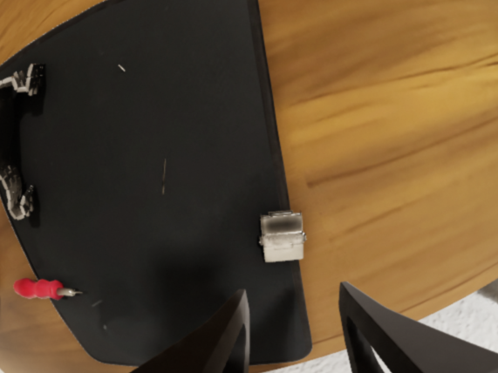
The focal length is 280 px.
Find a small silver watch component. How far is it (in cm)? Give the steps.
Position in the image: (280, 226)
Opposite edges: (259, 237), (306, 234)
Span in pixels = √((306 − 259)² + (237 − 234)²) = 47 px
Actual span ≈ 2.5 cm
Depth = focal length × actual span / span in pixels = 280 × 2.5 / 47 = 14.9 cm
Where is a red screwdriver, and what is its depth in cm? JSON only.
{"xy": [44, 292], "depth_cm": 14.9}
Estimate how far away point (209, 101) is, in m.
0.124
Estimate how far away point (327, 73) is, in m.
0.125
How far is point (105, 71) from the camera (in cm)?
11.2
